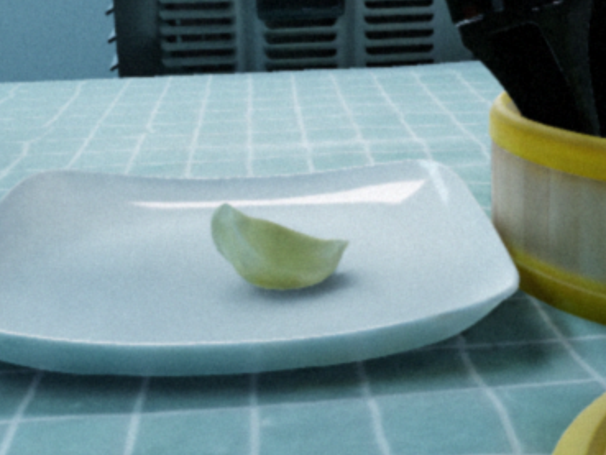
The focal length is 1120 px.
The white square plate at (427, 253) sits 51.6 cm from the camera.
The spot at pixel (542, 261) sits 46.6 cm from the camera.
The spot at pixel (368, 179) sits 59.8 cm from the camera.
The green dumpling at (304, 261) sits 46.6 cm from the camera.
The spot at pixel (306, 196) sits 59.9 cm from the camera.
The spot at pixel (306, 230) sits 55.6 cm from the camera.
The spot at pixel (447, 347) appears at a camera distance of 42.5 cm.
